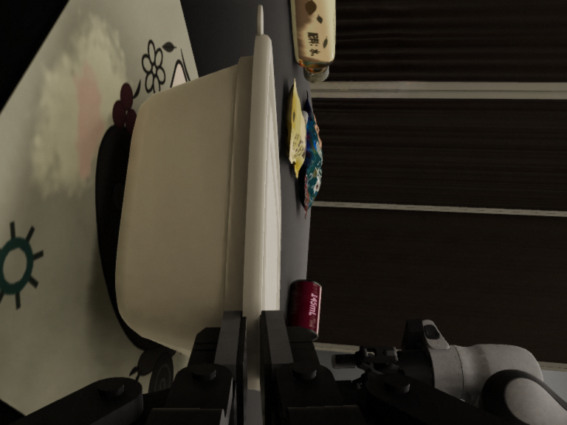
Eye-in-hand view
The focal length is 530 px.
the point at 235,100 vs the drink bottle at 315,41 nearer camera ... the point at 235,100
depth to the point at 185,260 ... 16.2cm
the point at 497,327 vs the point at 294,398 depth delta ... 164.1cm
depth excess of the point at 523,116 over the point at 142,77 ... 125.4cm
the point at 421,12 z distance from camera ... 134.5cm
